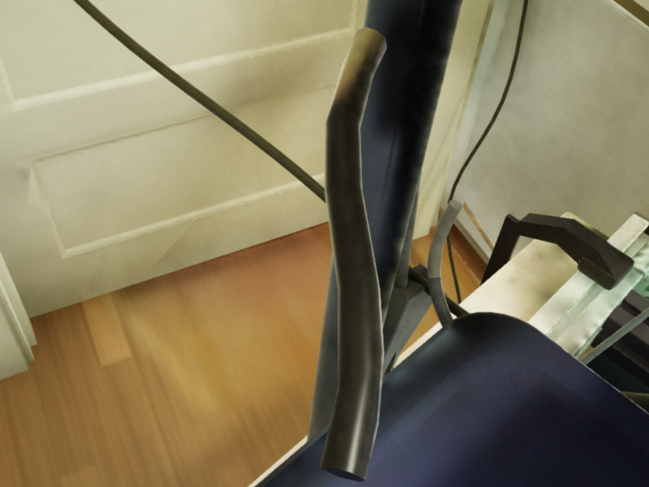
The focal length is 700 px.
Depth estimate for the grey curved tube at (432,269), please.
Roughly 33.2cm.
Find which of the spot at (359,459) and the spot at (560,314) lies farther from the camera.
The spot at (560,314).
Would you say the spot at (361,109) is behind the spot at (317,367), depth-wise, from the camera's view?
Nope.
